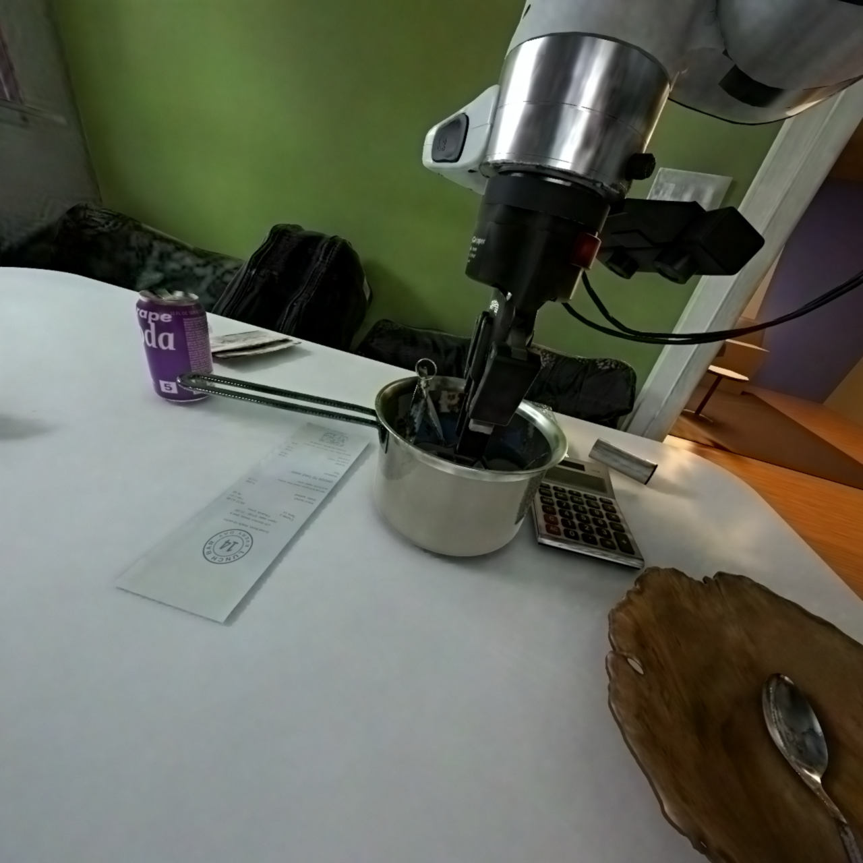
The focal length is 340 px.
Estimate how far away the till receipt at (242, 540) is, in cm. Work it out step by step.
Real size ≈ 23.7 cm
Edges: (166, 603), (368, 438)
Size in the image = √((368 - 166)² + (603 - 438)²) = 261 px
Distance = focal length × real size / size in the image = 340 × 23.7 / 261 = 30.9 cm
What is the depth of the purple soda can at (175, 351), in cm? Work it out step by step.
Real size ≈ 13.0 cm
Edges: (168, 289), (182, 401)
Size in the image = √((182 - 168)² + (401 - 289)²) = 113 px
Distance = focal length × real size / size in the image = 340 × 13.0 / 113 = 39.1 cm
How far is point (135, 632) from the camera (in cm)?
20.1
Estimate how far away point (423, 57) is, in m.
0.922
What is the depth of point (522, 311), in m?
0.202
